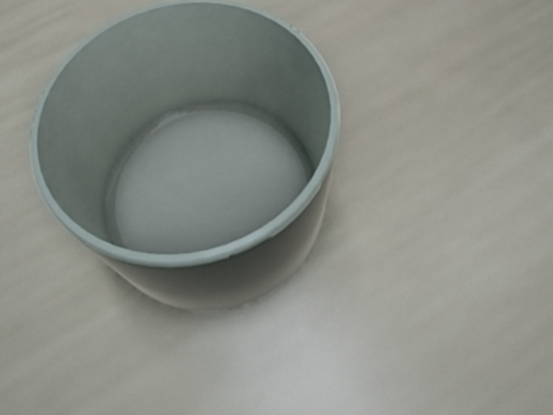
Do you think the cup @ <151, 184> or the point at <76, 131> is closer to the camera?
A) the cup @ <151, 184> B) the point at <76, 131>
B

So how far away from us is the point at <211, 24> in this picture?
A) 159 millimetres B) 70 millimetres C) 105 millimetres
C

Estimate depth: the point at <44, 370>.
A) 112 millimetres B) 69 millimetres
A

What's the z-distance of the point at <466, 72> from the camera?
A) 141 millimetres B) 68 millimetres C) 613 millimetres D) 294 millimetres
A

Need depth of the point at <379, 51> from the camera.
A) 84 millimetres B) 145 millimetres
B

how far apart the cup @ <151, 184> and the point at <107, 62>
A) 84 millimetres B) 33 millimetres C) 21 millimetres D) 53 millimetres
B

